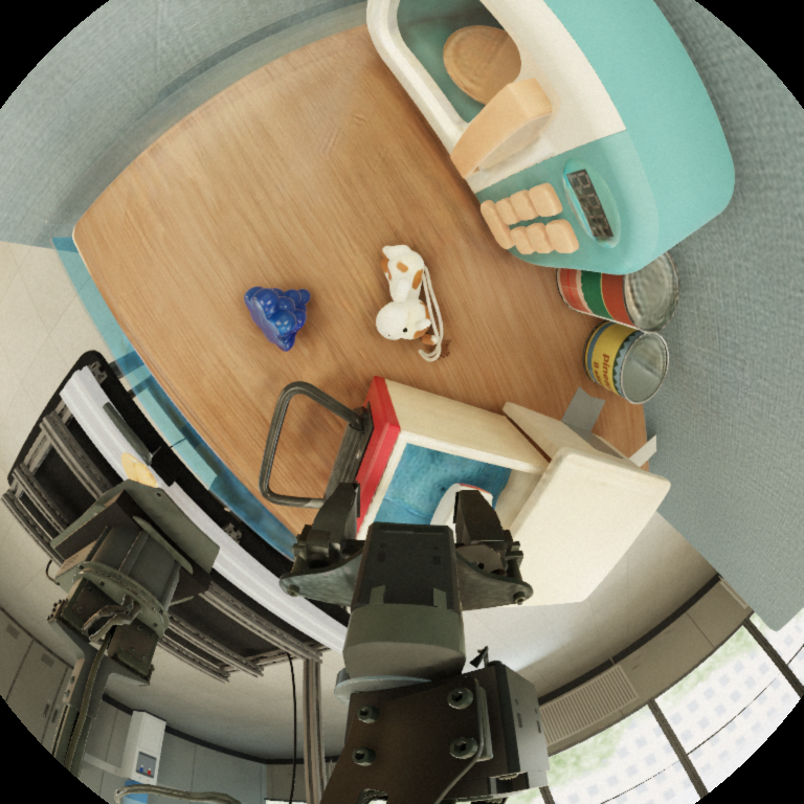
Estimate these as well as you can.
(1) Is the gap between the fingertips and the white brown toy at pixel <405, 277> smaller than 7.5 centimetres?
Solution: No.
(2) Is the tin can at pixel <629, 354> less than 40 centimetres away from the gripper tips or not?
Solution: Yes.
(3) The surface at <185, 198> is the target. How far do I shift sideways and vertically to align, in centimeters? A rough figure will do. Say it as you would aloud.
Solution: Sixteen centimetres left, then nineteen centimetres up.
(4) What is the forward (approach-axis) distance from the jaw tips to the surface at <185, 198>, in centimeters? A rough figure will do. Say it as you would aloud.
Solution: Seven centimetres.
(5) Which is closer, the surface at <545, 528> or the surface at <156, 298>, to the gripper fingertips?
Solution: The surface at <545, 528>.
